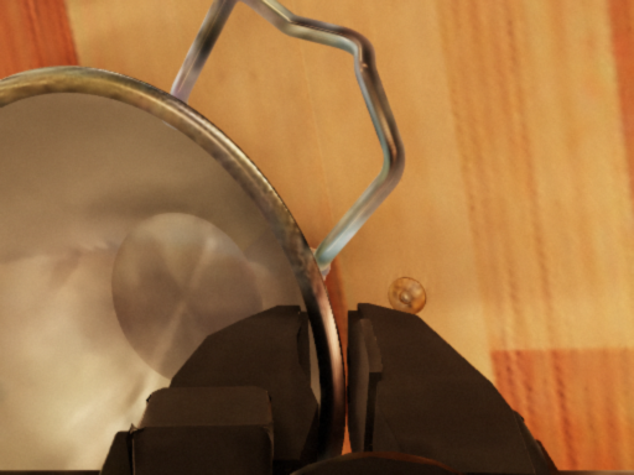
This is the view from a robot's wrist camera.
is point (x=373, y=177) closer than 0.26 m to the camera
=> Yes
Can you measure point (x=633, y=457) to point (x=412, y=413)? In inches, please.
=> 3.3 in
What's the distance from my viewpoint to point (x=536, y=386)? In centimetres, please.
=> 13.9 cm
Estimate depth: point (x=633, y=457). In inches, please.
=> 5.3 in
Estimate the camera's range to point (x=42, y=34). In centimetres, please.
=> 17.3 cm
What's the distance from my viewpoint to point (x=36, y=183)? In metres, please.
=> 0.143 m
